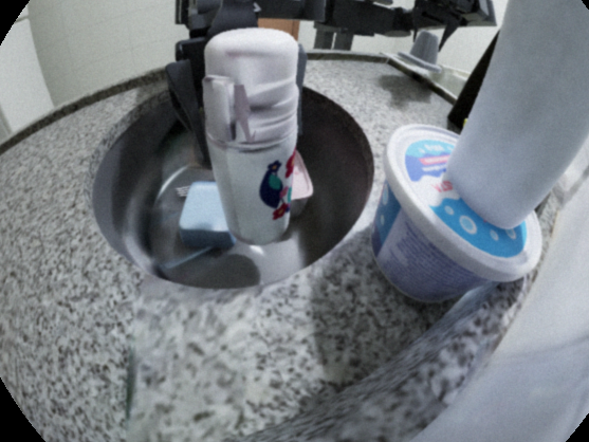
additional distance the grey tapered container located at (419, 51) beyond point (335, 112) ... 4.9 cm
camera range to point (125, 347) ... 10.7 cm
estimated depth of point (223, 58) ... 10.1 cm
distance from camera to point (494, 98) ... 6.9 cm
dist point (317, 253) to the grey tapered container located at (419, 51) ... 45.1 cm
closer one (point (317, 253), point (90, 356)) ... point (90, 356)
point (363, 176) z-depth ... 26.8 cm
